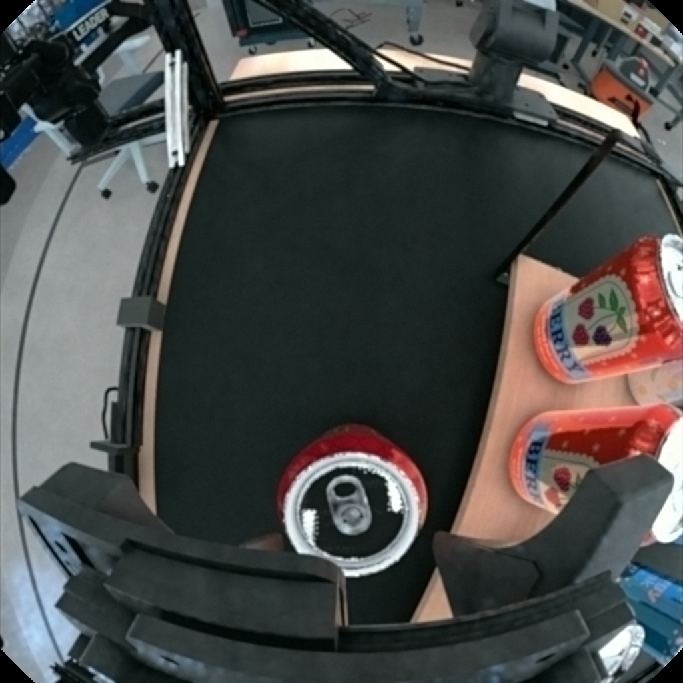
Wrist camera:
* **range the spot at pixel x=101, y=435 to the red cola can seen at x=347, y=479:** 145 cm
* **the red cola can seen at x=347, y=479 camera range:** 11 cm
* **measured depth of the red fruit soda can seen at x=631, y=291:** 10 cm
